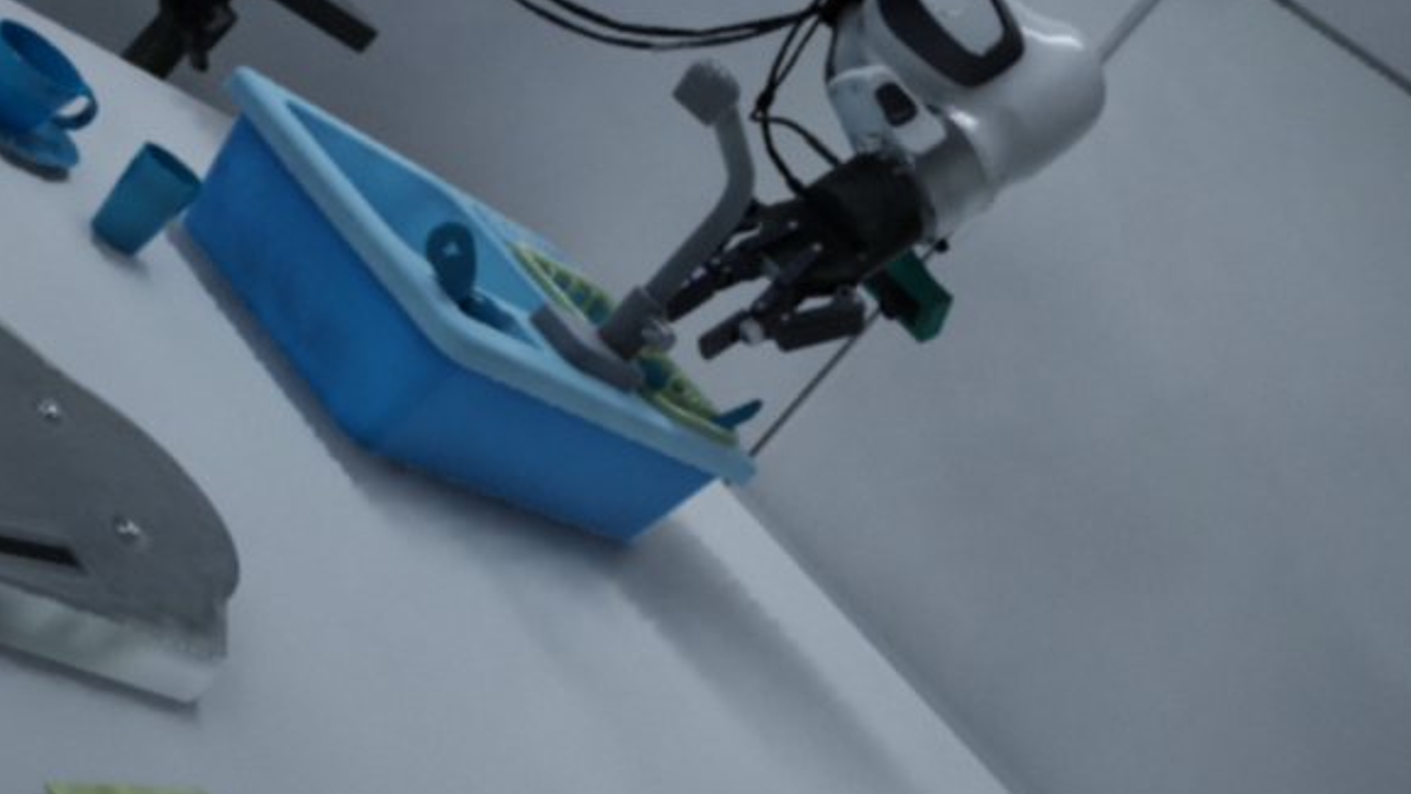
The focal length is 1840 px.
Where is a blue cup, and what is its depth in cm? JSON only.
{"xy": [155, 194], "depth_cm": 98.7}
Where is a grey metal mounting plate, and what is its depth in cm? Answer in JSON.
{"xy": [32, 445], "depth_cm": 67.4}
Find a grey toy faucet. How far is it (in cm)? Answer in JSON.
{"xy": [701, 98], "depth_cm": 104.6}
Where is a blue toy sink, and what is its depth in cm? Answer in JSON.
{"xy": [357, 182], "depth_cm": 123.0}
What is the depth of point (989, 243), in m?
1.71
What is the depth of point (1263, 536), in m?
1.53
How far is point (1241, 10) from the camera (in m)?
1.68
